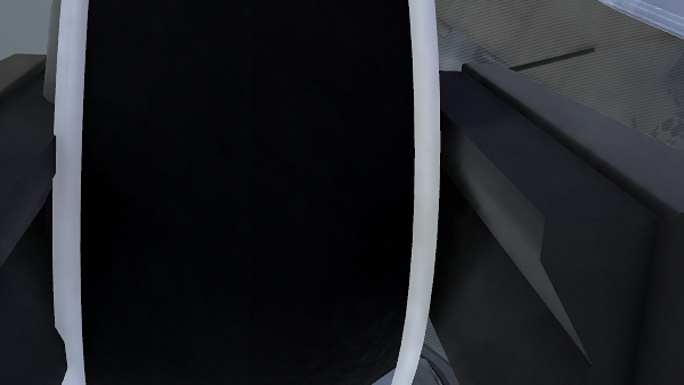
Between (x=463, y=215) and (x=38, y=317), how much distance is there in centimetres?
4.4

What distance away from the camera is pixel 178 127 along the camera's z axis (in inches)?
2.85

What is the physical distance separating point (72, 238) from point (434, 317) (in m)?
0.04

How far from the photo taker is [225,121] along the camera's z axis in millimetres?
73

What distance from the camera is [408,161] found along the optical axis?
0.08m

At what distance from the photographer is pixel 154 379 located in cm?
7.8

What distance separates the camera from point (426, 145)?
7.8cm

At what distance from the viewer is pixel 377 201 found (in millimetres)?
77

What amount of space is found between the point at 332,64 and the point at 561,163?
0.066 feet

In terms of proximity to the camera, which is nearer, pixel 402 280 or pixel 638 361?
pixel 638 361

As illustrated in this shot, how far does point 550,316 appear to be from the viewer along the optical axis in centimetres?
6.9

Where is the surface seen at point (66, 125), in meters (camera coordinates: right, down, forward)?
(-0.022, -0.005, 0.072)

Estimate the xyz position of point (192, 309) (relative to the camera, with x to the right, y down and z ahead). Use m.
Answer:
(-0.013, 0.010, 0.075)

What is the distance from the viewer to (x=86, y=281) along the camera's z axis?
0.07 metres

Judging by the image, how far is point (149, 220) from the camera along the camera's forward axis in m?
0.07

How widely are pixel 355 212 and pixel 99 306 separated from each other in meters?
0.02

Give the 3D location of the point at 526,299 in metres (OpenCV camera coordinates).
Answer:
(0.015, 0.009, 0.074)

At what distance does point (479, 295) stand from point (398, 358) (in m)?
0.01

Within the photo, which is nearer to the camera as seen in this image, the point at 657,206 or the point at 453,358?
the point at 657,206
